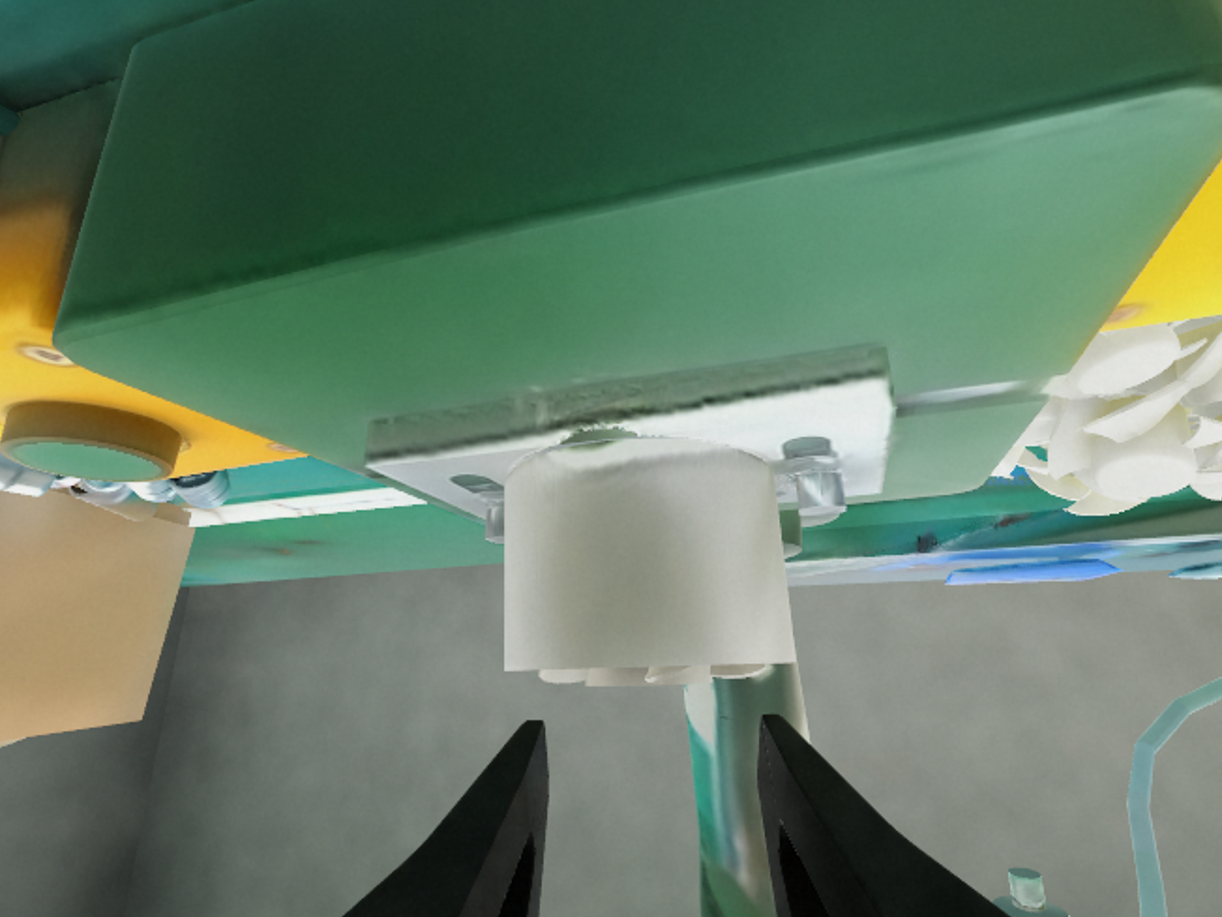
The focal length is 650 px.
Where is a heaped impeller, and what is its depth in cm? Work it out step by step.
Pixel: (1132, 450)
Opposite edges: (1135, 395), (1153, 496)
Apparent size = √((1153 - 1135)² + (496 - 395)²) = 103 px
Actual size ≈ 3.1 cm
Depth = focal length · actual size / apparent size = 650 · 3.1 / 103 = 19.6 cm
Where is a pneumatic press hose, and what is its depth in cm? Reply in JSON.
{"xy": [1151, 895], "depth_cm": 24.3}
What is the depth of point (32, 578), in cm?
33.2
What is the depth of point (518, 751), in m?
0.09
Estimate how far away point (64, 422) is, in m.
0.13
